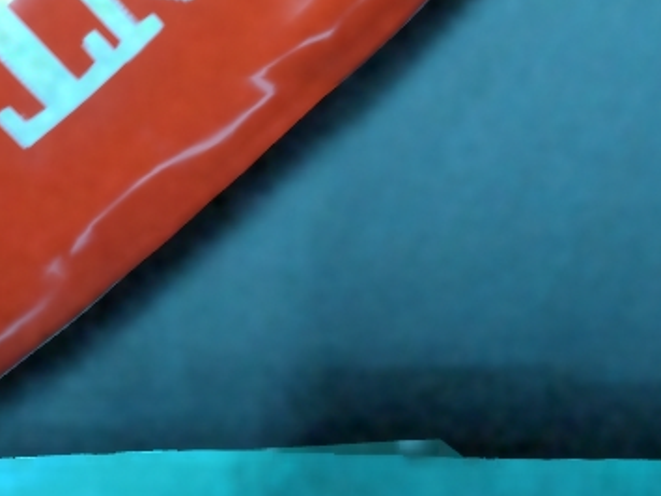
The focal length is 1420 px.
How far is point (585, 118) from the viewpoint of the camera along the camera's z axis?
97mm

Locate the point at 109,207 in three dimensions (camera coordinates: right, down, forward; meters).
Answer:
(-0.013, -0.002, 0.085)

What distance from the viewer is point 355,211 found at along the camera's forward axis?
0.319ft

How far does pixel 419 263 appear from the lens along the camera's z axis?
0.098 meters

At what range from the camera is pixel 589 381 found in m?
0.100

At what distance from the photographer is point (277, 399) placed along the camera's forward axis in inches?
3.90

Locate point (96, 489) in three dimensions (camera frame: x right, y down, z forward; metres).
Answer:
(-0.014, 0.014, 0.084)

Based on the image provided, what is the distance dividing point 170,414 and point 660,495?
0.111 feet

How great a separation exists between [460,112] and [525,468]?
2.5cm

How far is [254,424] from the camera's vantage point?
0.099 m

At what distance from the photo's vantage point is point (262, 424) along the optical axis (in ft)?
0.326

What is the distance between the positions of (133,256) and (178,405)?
1.5 cm

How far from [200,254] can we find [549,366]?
0.084 feet

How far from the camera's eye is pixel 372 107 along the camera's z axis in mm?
96

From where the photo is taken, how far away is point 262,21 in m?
0.083

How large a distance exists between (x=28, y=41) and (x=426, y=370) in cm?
3.6

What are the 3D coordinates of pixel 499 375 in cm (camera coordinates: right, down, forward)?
(1.2, 0.9, 10.0)
